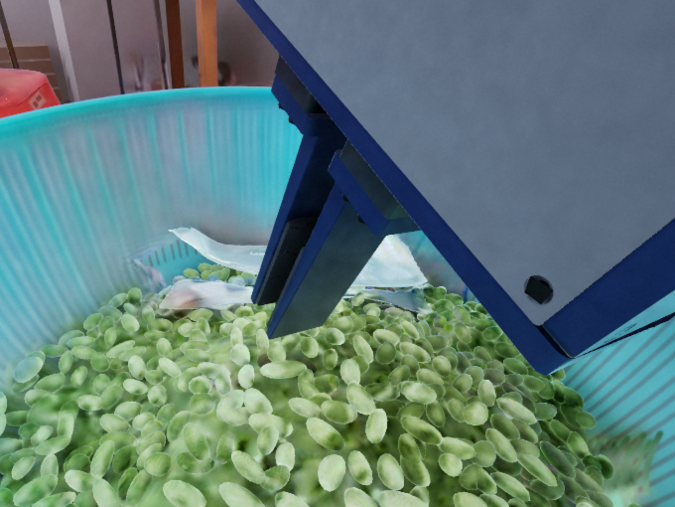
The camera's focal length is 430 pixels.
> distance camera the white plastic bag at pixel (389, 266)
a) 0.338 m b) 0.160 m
a) 0.338 m
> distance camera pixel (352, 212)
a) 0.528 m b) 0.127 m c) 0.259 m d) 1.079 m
b) 0.127 m
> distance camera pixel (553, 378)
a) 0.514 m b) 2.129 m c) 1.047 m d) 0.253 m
d) 0.253 m
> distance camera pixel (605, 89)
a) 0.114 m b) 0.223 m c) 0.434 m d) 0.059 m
d) 0.059 m
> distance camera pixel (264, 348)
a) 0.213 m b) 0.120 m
a) 0.213 m
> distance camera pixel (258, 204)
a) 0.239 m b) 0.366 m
b) 0.366 m
